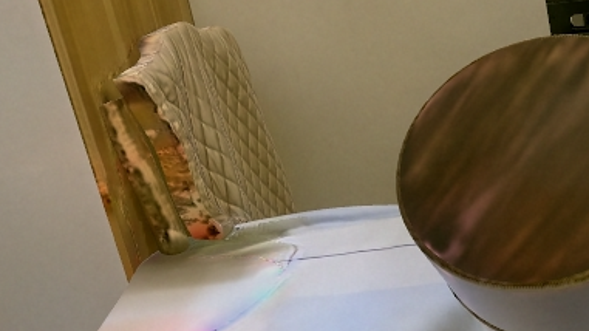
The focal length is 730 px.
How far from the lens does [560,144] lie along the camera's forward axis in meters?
0.25

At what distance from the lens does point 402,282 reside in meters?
0.56

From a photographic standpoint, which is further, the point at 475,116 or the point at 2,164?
the point at 2,164

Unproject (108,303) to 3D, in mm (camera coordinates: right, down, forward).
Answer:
(-180, 134, 700)

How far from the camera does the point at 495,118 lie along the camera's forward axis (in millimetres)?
272

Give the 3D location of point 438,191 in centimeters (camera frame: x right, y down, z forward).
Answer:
(5.3, 0.9, 26.9)

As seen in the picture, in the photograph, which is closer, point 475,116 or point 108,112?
point 475,116

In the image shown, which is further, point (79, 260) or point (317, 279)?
point (79, 260)

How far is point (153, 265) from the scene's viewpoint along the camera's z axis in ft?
2.25

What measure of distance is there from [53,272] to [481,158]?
532mm

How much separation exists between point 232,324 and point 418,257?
160mm

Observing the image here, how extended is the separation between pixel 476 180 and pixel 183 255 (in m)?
0.47

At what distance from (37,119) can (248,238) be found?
8.65 inches

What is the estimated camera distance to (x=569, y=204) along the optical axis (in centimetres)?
24.1

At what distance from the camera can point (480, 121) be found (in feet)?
0.90

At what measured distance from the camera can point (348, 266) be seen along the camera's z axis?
599mm

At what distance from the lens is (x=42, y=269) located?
0.69m
